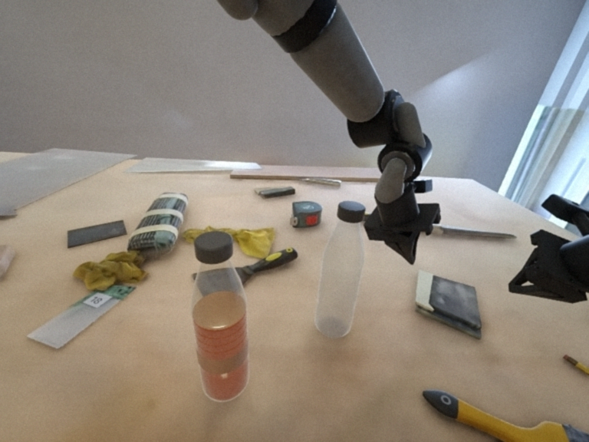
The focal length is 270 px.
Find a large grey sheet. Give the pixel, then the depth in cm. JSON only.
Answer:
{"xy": [41, 174], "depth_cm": 92.1}

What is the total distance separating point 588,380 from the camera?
13.97 inches

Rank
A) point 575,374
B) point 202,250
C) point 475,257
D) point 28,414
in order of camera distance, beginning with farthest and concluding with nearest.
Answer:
point 475,257 > point 575,374 > point 28,414 > point 202,250

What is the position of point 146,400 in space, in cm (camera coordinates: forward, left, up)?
(30.2, 16.6, -20.2)

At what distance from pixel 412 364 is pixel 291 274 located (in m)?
0.244

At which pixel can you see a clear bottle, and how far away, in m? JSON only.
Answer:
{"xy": [343, 290], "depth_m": 0.344}

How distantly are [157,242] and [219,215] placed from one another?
0.223 metres

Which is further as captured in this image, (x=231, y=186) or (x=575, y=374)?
(x=231, y=186)

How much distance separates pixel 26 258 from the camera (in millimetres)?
516

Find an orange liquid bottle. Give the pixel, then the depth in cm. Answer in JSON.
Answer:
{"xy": [219, 381], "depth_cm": 28.1}

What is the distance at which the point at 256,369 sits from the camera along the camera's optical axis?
13.47 inches

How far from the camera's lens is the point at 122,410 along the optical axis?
29.1cm

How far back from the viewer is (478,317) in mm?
426

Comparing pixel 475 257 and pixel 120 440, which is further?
pixel 475 257

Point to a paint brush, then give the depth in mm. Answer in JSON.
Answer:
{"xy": [480, 419], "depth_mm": 292}

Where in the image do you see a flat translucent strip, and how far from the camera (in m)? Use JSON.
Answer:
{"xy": [51, 333], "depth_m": 0.369}

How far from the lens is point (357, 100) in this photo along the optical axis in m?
0.295

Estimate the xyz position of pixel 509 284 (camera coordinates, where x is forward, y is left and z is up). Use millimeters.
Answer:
(413, -330, -97)

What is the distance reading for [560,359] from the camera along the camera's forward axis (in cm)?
38.1

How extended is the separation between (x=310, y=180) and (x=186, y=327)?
708 mm

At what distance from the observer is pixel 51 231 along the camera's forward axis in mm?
607

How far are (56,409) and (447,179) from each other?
1.312 meters
